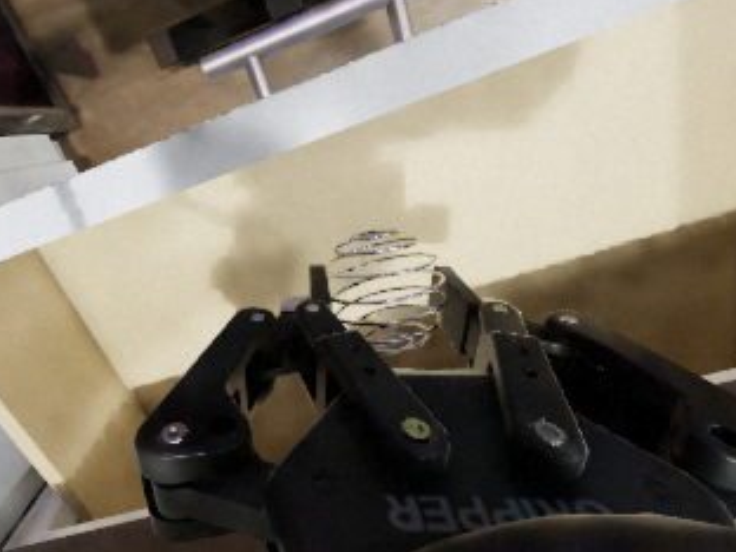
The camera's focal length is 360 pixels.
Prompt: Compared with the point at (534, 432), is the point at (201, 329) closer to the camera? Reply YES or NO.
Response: NO.

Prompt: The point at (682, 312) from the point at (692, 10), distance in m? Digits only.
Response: 0.214

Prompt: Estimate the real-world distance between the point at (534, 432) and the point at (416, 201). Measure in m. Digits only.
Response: 0.205

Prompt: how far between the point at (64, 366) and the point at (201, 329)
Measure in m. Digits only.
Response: 0.102

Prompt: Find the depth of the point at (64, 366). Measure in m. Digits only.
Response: 0.225

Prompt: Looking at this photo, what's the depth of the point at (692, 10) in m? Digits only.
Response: 0.252

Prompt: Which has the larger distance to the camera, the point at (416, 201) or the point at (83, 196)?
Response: point at (416, 201)

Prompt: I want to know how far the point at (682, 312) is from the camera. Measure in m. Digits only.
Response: 0.347

